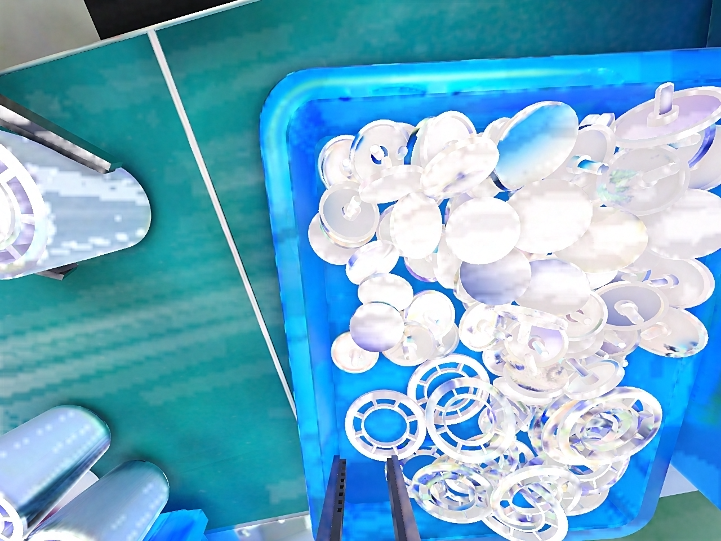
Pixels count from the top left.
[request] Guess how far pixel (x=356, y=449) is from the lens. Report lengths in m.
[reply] ~0.182m
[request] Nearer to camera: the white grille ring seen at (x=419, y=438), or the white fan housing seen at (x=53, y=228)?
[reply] the white fan housing
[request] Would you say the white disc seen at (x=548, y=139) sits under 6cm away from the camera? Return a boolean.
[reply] false
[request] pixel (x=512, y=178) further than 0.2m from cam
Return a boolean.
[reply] false
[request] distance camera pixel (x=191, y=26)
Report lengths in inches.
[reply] ~4.7in
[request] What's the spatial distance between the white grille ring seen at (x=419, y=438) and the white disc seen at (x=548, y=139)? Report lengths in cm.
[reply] ~19.3cm
